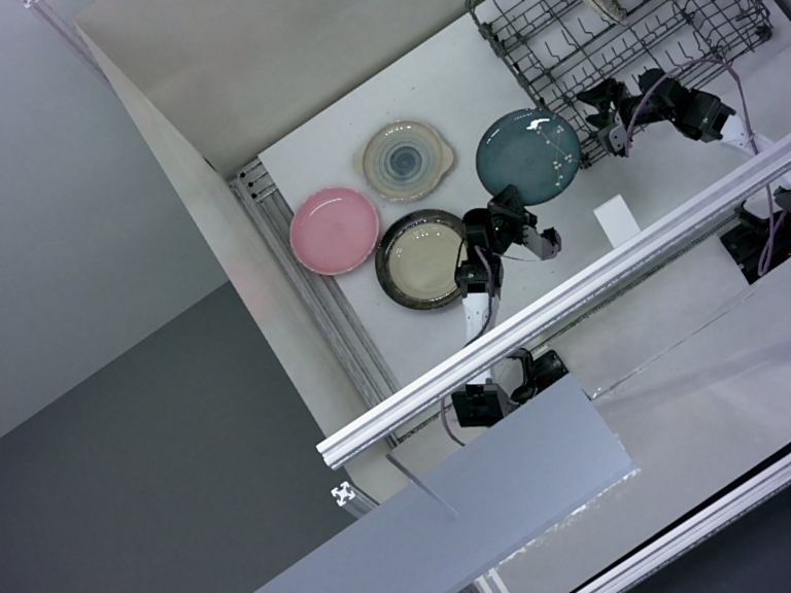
(1) will need to grip the beige shallow dish @ <402, 158>, how wide is it
Solution: 19 cm
(2) Would the pink dish @ <339, 246> make it through a 30 cm-wide passage? Yes or no?
Solution: Yes
